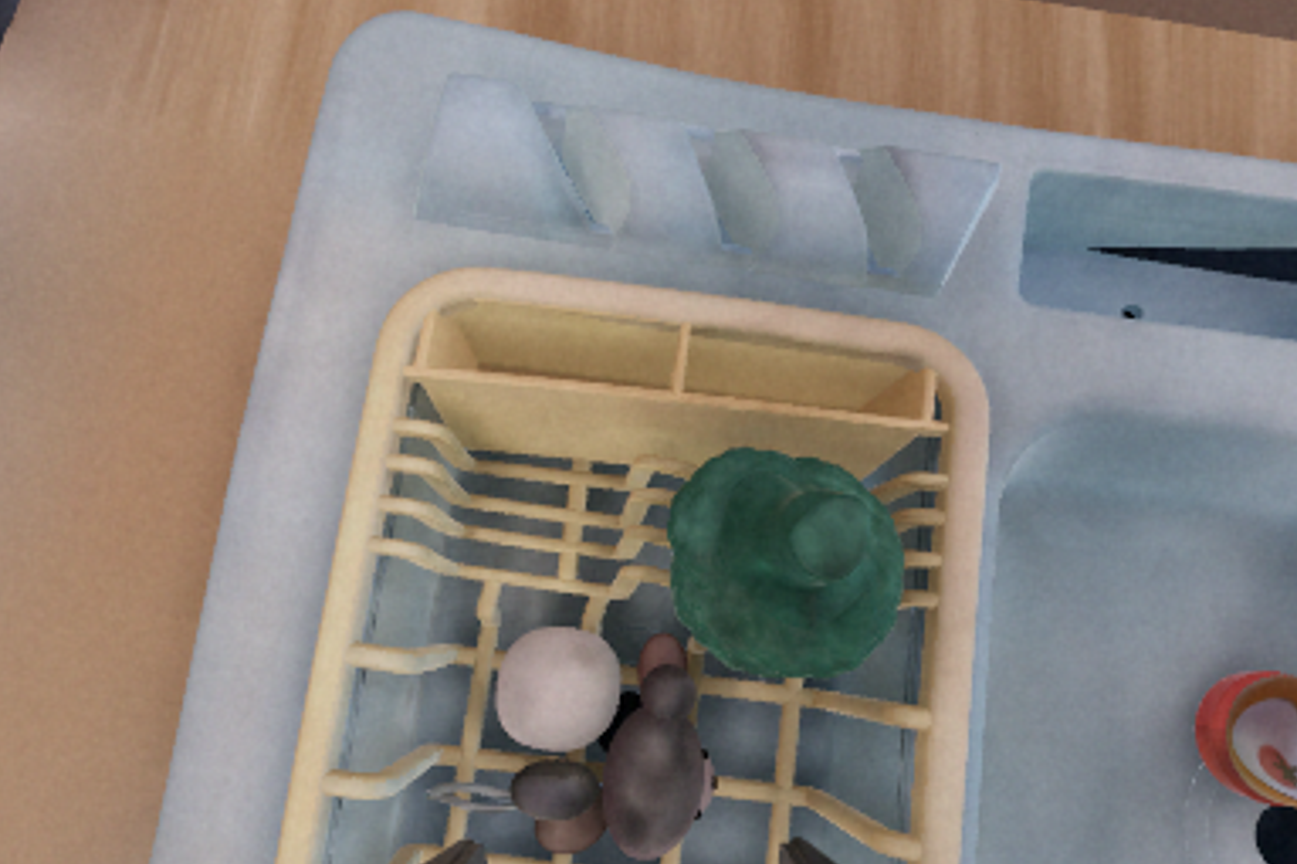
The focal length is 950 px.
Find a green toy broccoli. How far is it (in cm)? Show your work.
Position in the image: (817, 611)
Opposite edges: (671, 562), (903, 562)
Apparent size = 903 - 671 = 232 px
True size ≈ 4.7 cm
Depth = focal length · true size / apparent size = 950 · 4.7 / 232 = 19.2 cm
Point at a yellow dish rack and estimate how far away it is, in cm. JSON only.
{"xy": [665, 418], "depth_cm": 20.9}
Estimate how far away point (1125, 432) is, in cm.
22.3
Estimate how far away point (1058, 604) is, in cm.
26.0
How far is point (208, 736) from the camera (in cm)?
19.0
